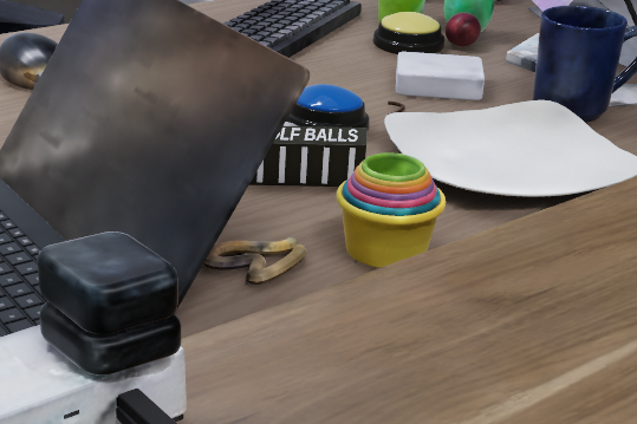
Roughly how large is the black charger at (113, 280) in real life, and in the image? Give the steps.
Actual span ≈ 7.2 cm
Edges: (45, 297), (173, 267)
Span in pixels = sqrt((173 - 45)^2 + (297 - 267)^2) = 131 px
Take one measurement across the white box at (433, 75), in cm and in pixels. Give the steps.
Actual span ≈ 9.4 cm
Edges: (396, 73), (484, 79)
Span in pixels = sqrt((484 - 396)^2 + (79 - 73)^2) = 88 px
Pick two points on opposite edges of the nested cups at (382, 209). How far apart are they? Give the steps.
Actual span ≈ 8.3 cm
Edges: (343, 217), (445, 197)
Span in pixels = sqrt((445 - 343)^2 + (217 - 197)^2) = 104 px
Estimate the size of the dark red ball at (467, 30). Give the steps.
Actual span ≈ 4.1 cm
Edges: (445, 30), (480, 30)
Span in pixels = 480 - 445 = 35 px
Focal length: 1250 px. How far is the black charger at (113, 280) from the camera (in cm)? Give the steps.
Distance = focal length * actual span / span in pixels = 1250 * 7.2 / 131 = 68.7 cm
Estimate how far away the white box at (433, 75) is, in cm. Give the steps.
Distance = focal length * actual span / span in pixels = 1250 * 9.4 / 88 = 133.5 cm
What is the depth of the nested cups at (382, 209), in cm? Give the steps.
Distance = focal length * actual span / span in pixels = 1250 * 8.3 / 104 = 99.8 cm
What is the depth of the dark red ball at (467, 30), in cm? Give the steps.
Distance = focal length * actual span / span in pixels = 1250 * 4.1 / 35 = 146.4 cm
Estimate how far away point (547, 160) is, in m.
1.185
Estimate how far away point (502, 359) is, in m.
0.776
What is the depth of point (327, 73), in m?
1.390
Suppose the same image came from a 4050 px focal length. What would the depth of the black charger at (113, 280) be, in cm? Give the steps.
Distance = focal length * actual span / span in pixels = 4050 * 7.2 / 131 = 222.6 cm
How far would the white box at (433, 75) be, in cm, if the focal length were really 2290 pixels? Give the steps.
Distance = focal length * actual span / span in pixels = 2290 * 9.4 / 88 = 244.6 cm
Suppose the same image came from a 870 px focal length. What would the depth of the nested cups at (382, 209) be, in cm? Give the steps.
Distance = focal length * actual span / span in pixels = 870 * 8.3 / 104 = 69.4 cm
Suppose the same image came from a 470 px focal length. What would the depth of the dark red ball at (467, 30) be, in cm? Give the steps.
Distance = focal length * actual span / span in pixels = 470 * 4.1 / 35 = 55.1 cm
